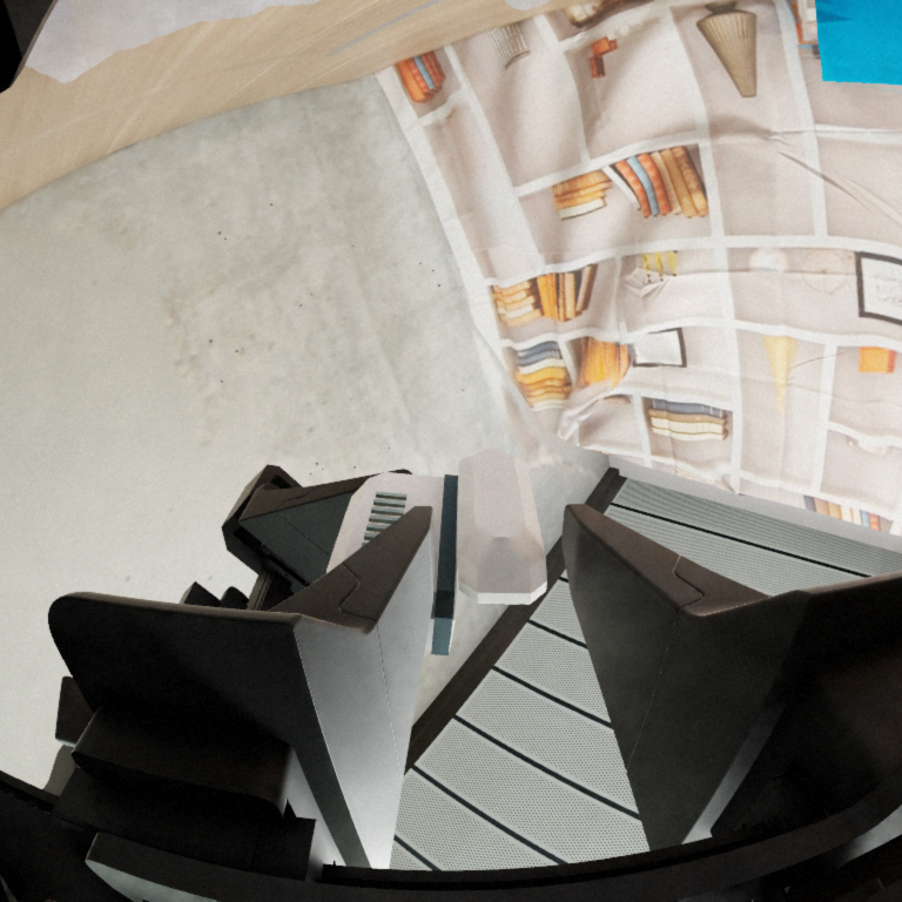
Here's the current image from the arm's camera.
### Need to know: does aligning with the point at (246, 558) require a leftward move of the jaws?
yes

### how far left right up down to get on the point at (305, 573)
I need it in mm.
The move is 71 millimetres to the left and 59 millimetres down.

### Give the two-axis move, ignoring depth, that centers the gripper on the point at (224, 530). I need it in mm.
Roughly 111 millimetres to the left and 47 millimetres down.

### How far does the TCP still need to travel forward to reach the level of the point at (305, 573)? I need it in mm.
About 67 millimetres.

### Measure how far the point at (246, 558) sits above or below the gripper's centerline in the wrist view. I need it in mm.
Move 63 millimetres down.

